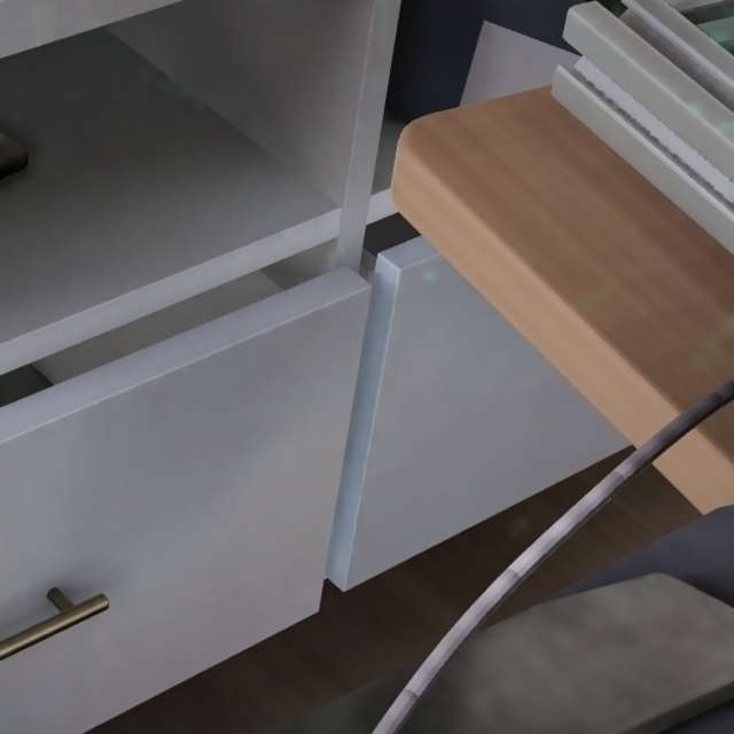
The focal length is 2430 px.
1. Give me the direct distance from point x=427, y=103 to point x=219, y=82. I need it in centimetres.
12 cm
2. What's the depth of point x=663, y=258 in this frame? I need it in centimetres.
81 cm
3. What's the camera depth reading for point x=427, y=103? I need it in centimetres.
143 cm
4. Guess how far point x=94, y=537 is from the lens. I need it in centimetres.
132 cm
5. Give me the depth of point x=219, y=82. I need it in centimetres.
141 cm
